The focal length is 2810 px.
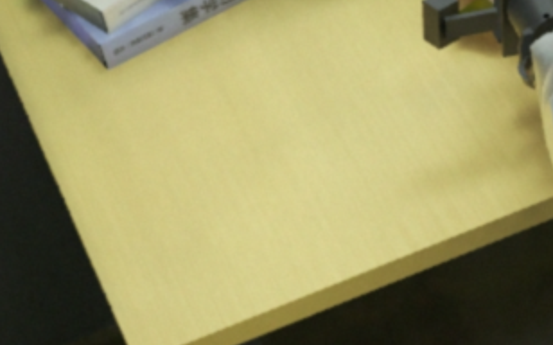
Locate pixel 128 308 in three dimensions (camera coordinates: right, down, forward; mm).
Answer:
(-133, 121, 2524)

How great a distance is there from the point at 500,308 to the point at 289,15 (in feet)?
2.715

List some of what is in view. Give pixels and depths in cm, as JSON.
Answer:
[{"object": "blue book", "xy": [185, 4], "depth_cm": 280.4}]

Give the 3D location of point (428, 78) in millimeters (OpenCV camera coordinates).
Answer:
(145, -90, 2677)

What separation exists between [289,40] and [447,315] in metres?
0.841

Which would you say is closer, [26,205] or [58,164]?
[58,164]

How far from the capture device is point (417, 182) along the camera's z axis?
2565mm

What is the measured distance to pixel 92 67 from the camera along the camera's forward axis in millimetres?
2809

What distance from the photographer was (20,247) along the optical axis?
3513 millimetres

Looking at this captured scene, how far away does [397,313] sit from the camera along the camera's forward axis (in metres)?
3.549

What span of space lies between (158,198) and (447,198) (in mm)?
280

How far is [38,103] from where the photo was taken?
278.4 centimetres

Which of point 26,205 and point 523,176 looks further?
point 26,205

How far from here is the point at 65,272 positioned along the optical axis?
3.568 m

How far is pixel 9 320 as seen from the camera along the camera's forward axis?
3580mm

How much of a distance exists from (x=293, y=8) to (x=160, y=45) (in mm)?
138

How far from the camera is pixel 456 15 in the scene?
2465 mm

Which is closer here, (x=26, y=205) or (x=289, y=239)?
(x=289, y=239)
